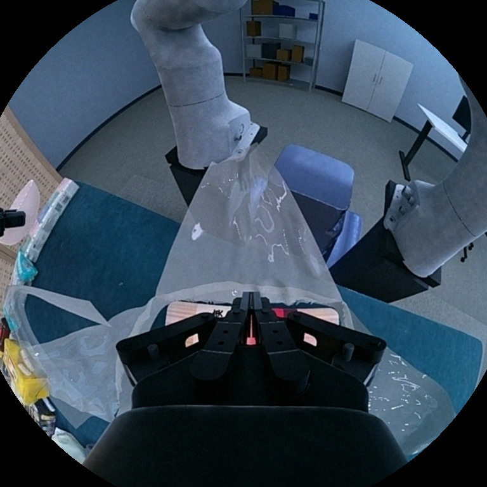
TCP lateral offset to the translucent plastic bag at pixel <206, 261> ... 4.7cm left
left/right shift for pixel <216, 151> ... 6.8cm left
alignment offset from the gripper axis to pixel <255, 137> ... 1.0cm right, 27.5cm up
the translucent plastic bag at pixel <206, 261> up/down offset (gripper frame) ... 2.6cm up
